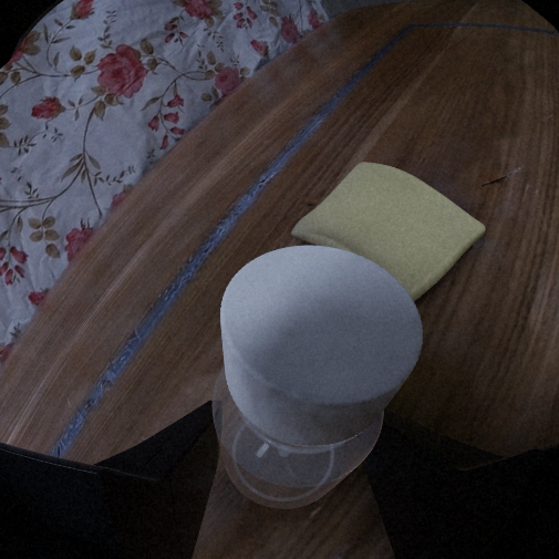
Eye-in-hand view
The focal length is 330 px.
### Let me know the depth of pixel x=438, y=161.
22.1cm

### Please tell me the depth of pixel x=125, y=149 as seen from the camera.
44.0cm

### The clear bottle at x=299, y=485: less than 3cm from camera?
no

### Say which is nearer to the lens: the white bottle cap at x=333, y=331 or pixel x=498, y=244.
the white bottle cap at x=333, y=331

### Farther one, pixel x=384, y=456 or pixel x=320, y=169?
pixel x=320, y=169

